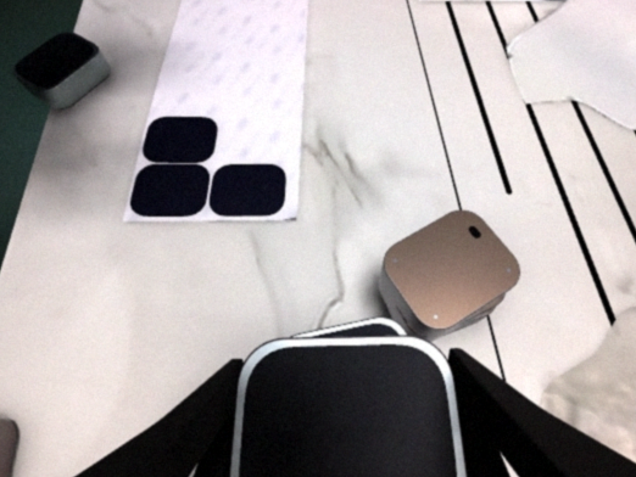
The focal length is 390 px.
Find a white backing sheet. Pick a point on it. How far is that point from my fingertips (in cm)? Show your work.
Where the fingertips would meet: pixel (344, 371), depth: about 11.0 cm
White backing sheet: pixel (260, 107), depth: about 30.0 cm
Ahead = object depth - fingertip depth = 30.0 - 11.0 = 19.0 cm
Right of the fingertips: about -6.3 cm
Down from the fingertips: about -14.0 cm
Distance = sqrt(ahead^2 + right^2 + down^2) = sqrt(19.0^2 + (-6.3)^2 + (-14.0)^2) = 24.4 cm
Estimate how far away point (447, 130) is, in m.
0.292
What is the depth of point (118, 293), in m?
0.240
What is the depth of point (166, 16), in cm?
35.0
